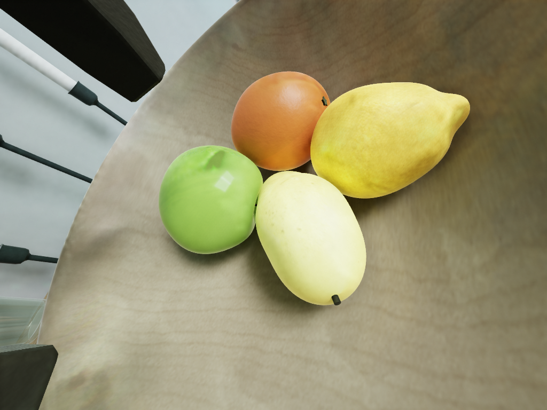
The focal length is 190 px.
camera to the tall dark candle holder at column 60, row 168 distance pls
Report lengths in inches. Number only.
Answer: 13.3
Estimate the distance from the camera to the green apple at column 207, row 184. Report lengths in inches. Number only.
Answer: 4.7
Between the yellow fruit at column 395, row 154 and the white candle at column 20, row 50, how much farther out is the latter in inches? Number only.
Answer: 7.6
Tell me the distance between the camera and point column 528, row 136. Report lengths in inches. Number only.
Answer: 3.3
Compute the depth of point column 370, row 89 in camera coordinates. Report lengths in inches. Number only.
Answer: 3.7
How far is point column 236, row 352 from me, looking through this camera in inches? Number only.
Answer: 4.2
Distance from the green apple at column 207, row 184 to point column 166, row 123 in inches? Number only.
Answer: 5.0
